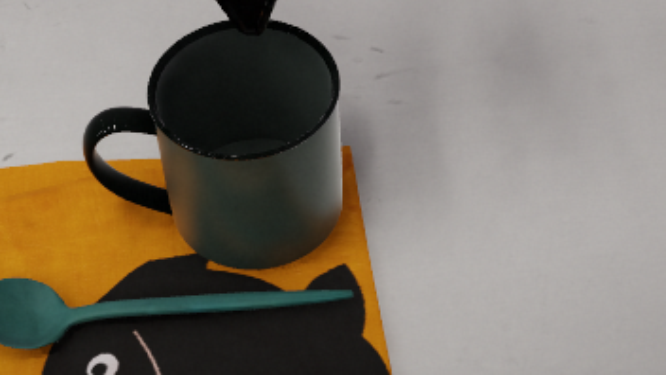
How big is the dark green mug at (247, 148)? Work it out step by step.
Real span ≈ 11.9 cm
Opposite edges: (159, 60), (331, 232)
Span in pixels = √((331 − 159)² + (232 − 60)²) = 243 px
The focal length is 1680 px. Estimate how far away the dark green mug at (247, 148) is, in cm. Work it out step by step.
Depth = focal length × real span / span in pixels = 1680 × 11.9 / 243 = 82.3 cm
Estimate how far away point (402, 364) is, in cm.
77.2
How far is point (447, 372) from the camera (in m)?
0.77
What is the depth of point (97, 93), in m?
0.92
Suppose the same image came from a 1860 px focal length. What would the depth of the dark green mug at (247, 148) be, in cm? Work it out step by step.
Depth = focal length × real span / span in pixels = 1860 × 11.9 / 243 = 91.1 cm
